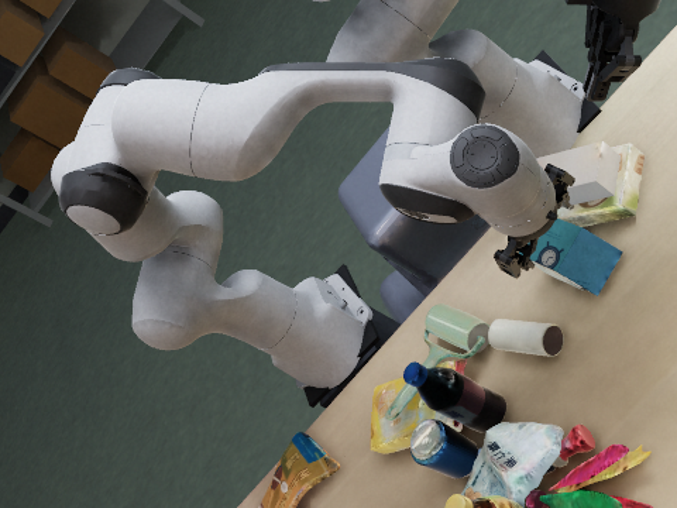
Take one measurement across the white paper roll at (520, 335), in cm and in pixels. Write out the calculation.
Physical span ≈ 10.7 cm
Endpoints: (488, 331), (563, 342)
Span in pixels = √((563 - 488)² + (342 - 331)²) = 76 px
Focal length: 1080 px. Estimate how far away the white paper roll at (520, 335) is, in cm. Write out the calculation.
Depth = focal length · physical span / span in pixels = 1080 · 10.7 / 76 = 152.1 cm
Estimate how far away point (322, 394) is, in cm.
179.0
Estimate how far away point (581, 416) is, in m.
1.386
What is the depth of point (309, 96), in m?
1.230
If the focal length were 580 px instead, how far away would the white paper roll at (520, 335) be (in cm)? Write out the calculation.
Depth = focal length · physical span / span in pixels = 580 · 10.7 / 76 = 81.7 cm
